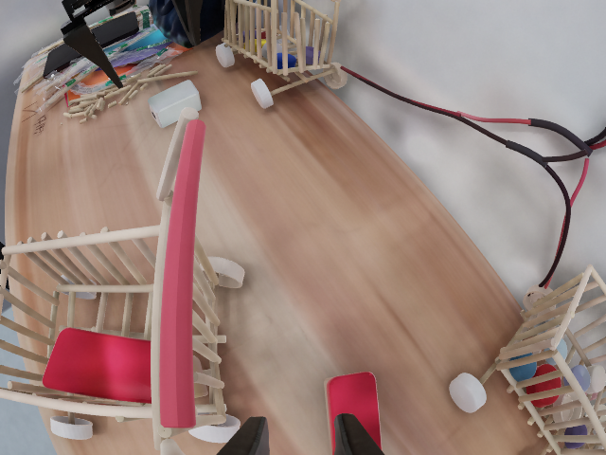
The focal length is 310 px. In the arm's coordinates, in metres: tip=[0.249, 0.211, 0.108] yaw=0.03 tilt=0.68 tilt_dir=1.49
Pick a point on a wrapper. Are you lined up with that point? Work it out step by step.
Wrapper: pixel (82, 87)
Where the gripper would land if lowered vertically: (286, 401)
Gap right in the picture ≈ -0.279 m
Gap up in the picture ≈ 0.317 m
Picture right, in the arm's axes = (cos(yaw), sin(yaw)) = (cos(0.03), sin(0.03)) = (1.000, 0.030)
Picture up, in the arm's axes = (-sin(yaw), cos(yaw)) = (-0.030, 1.000)
Move = gap right * picture right + gap up * picture up = -0.279 * (1.000, 0.030) + 0.317 * (-0.030, 1.000) = (-0.289, 0.309) m
Target = tip + move = (0.249, 0.211) + (-0.289, 0.309) = (-0.040, 0.520) m
Distance to move = sqrt((-0.289)^2 + 0.309^2) = 0.423 m
Lined up (within 0.02 m)? 0.423 >= 0.02, so no
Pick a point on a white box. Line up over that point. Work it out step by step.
White box: pixel (179, 99)
Where the gripper would land if lowered vertically: (286, 401)
Gap right in the picture ≈ -0.114 m
Gap up in the picture ≈ 0.255 m
Picture right, in the arm's axes = (cos(yaw), sin(yaw)) = (cos(0.03), sin(0.03)) = (1.000, 0.030)
Picture up, in the arm's axes = (-sin(yaw), cos(yaw)) = (-0.030, 1.000)
Move = gap right * picture right + gap up * picture up = -0.114 * (1.000, 0.030) + 0.255 * (-0.030, 1.000) = (-0.122, 0.252) m
Target = tip + move = (0.249, 0.211) + (-0.122, 0.252) = (0.127, 0.463) m
Distance to move = sqrt((-0.122)^2 + 0.252^2) = 0.280 m
Lined up before the move (within 0.02 m)? 0.280 >= 0.02, so no
